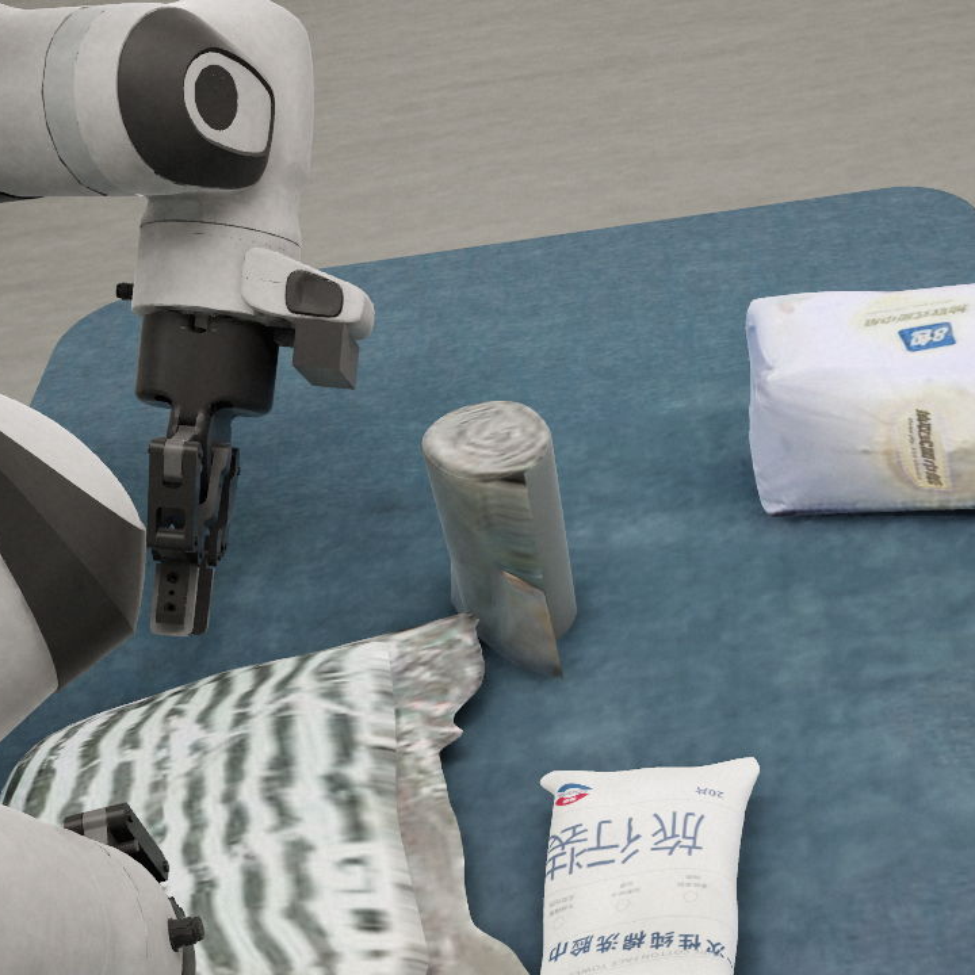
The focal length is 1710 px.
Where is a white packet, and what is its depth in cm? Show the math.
Position in the image: (638, 914)
Opposite edges: (547, 865), (738, 865)
Size in pixels = 738 - 547 = 191 px
Physical size: about 8.8 cm
Distance from the camera = focal length * physical size / size in pixels = 1710 * 8.8 / 191 = 78.8 cm
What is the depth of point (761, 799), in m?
0.850
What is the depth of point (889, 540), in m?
0.982
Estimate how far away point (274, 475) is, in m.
1.115
